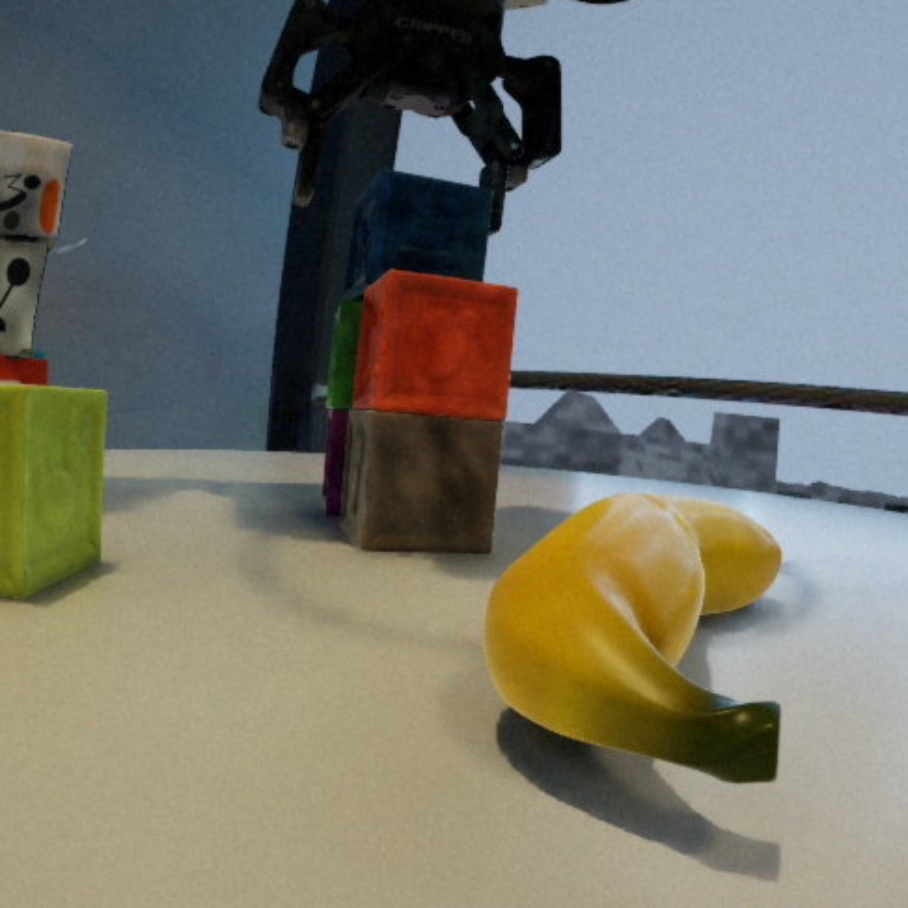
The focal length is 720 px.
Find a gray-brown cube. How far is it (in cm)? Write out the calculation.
Pixel: (401, 468)
Edge pixels: (414, 553), (426, 413)
Size in pixels = √((426 - 414)² + (553 - 413)²) = 141 px
True size ≈ 5.4 cm
Depth = focal length · true size / size in pixels = 720 · 5.4 / 141 = 27.6 cm
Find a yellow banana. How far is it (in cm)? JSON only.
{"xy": [569, 655], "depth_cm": 9.5}
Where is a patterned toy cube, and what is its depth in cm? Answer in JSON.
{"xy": [2, 206], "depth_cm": 36.7}
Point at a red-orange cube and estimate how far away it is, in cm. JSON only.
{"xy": [468, 327], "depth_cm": 27.7}
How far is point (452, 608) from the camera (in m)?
0.202
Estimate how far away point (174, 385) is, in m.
1.466
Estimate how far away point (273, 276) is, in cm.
163.0
